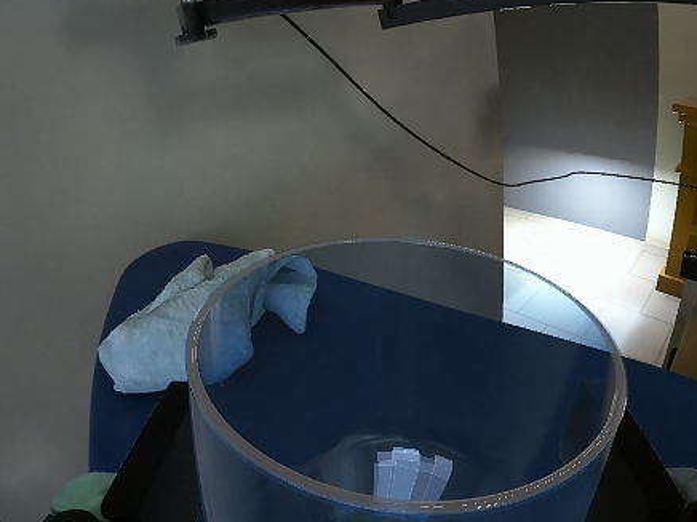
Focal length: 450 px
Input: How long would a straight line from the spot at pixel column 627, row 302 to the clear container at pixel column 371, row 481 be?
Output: about 1948 millimetres
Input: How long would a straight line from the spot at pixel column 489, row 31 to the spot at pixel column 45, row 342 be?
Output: about 892 millimetres
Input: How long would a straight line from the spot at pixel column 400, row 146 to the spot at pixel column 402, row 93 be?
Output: about 86 millimetres
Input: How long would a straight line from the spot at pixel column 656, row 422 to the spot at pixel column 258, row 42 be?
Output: about 544 millimetres
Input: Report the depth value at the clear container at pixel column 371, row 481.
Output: about 139 millimetres
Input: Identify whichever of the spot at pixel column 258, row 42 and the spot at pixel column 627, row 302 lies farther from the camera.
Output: the spot at pixel column 627, row 302
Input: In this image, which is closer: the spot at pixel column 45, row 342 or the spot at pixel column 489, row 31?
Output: the spot at pixel column 45, row 342
